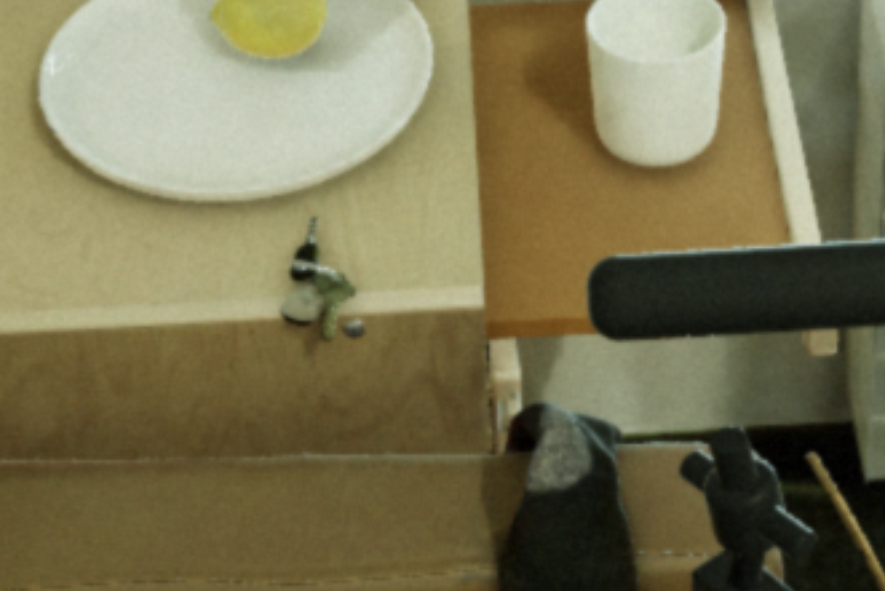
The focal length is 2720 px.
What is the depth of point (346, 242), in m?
1.714
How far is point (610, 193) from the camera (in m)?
1.798
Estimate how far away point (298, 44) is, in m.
1.827
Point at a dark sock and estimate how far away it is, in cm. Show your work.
Location: (554, 560)
Edge pixels: (500, 556), (630, 544)
Size in the image = sqrt((630 - 500)**2 + (556 - 544)**2) = 131 px
True size ~ 7.4 cm
Depth = focal length * true size / size in the image = 2720 * 7.4 / 131 = 153.6 cm
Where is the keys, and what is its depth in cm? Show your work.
Location: (303, 298)
Edge pixels: (291, 266), (355, 293)
Size in the image = sqrt((355 - 291)**2 + (293 - 266)**2) = 69 px
True size ~ 4.3 cm
Depth = focal length * true size / size in the image = 2720 * 4.3 / 69 = 169.5 cm
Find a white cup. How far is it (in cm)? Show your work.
Location: (680, 52)
Edge pixels: (591, 66), (721, 66)
Size in the image = 721 - 591 = 130 px
True size ~ 8.4 cm
Depth = focal length * true size / size in the image = 2720 * 8.4 / 130 = 175.8 cm
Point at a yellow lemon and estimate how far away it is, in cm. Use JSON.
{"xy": [271, 6], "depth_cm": 181.2}
